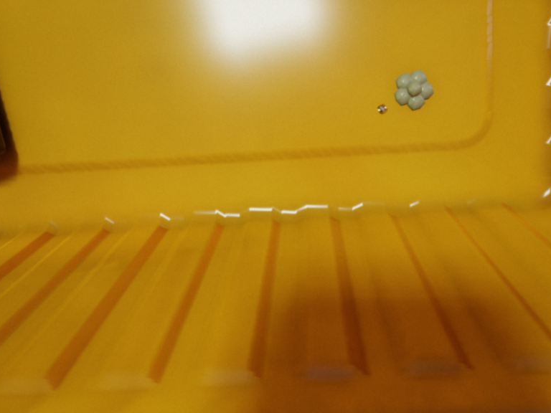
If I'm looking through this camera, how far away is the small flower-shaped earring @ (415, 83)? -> 0.090 m
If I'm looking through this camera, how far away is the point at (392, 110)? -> 0.093 m
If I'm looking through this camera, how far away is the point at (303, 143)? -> 0.096 m
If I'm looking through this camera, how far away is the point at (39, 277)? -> 0.084 m
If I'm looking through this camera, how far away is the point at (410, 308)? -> 0.062 m
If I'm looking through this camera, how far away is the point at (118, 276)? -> 0.081 m
